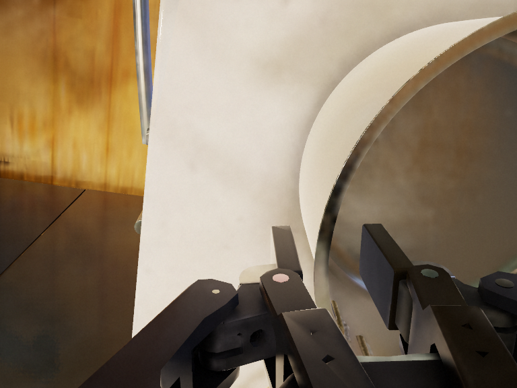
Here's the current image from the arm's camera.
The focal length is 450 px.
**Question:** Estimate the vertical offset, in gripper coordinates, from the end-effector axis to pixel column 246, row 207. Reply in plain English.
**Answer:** The gripper's vertical error to pixel column 246, row 207, expressed in its own frame, is 15 millimeters down.

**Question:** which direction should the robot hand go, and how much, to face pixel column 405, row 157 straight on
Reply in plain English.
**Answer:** The horizontal and vertical correction to target pixel column 405, row 157 is 58 millimeters right and 15 millimeters up.

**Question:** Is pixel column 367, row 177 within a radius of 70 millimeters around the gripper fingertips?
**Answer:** Nope.

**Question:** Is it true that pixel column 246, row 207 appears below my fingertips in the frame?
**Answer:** Nope.

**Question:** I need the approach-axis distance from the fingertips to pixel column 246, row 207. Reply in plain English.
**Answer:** The approach-axis offset between the TCP and pixel column 246, row 207 is 84 millimeters.

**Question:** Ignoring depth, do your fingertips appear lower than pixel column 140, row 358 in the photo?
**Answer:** Nope.

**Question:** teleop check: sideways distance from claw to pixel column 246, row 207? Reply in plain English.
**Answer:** The horizontal offset in the image from the tool tip to pixel column 246, row 207 is 29 millimeters left.

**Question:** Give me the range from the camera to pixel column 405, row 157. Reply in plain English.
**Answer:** The depth at pixel column 405, row 157 is 243 millimeters.

